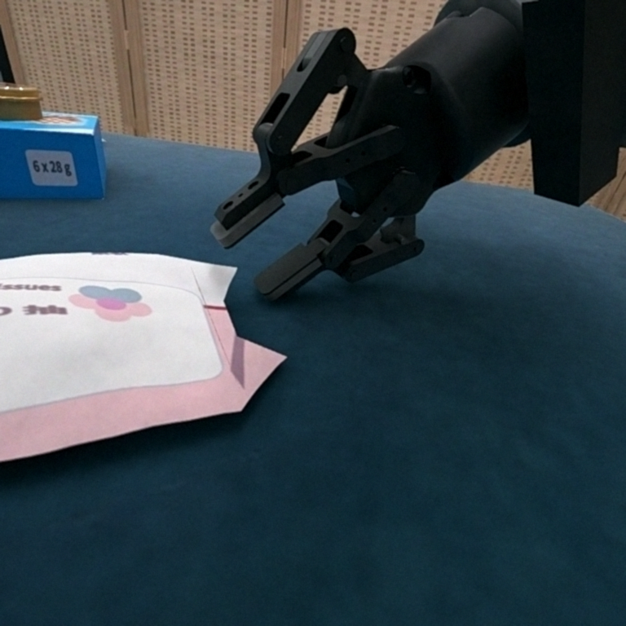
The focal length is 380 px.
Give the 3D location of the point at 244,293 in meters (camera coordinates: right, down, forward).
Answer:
(-0.040, -0.012, 0.224)

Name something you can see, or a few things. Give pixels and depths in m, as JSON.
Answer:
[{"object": "small round tin", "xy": [16, 108], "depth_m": 0.325}, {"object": "blue cookie box", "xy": [37, 150], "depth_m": 0.308}]

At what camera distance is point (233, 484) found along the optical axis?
4.61 inches

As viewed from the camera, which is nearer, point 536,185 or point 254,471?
point 254,471

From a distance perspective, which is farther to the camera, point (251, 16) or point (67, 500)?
point (251, 16)

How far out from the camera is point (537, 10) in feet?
0.463

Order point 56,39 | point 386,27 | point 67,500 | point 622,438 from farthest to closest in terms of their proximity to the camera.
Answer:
point 56,39
point 386,27
point 622,438
point 67,500

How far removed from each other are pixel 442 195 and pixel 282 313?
421 millimetres

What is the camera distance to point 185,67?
1087 mm

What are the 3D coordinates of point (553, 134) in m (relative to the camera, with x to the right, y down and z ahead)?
(0.109, -0.081, 0.170)

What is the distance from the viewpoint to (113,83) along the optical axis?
114.6cm

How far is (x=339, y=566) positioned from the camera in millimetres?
100

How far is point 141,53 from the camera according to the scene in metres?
1.105

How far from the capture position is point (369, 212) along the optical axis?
206 millimetres

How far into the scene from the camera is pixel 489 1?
7.15 inches

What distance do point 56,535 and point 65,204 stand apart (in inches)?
11.99

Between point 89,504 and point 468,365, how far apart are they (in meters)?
0.163

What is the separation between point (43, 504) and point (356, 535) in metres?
0.088
